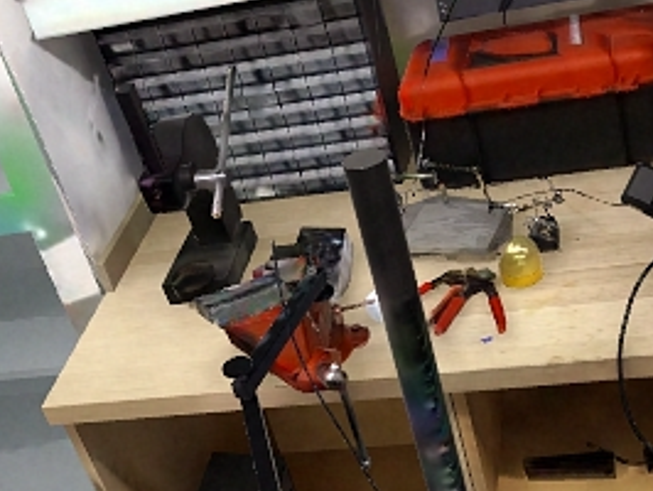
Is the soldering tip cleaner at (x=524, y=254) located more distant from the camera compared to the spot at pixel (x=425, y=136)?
No
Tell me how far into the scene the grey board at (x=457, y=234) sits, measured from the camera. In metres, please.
Roughly 1.92 metres
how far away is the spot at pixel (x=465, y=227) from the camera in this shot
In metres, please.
Roughly 1.94 metres
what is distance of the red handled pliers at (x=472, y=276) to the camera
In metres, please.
Roughly 1.85 metres
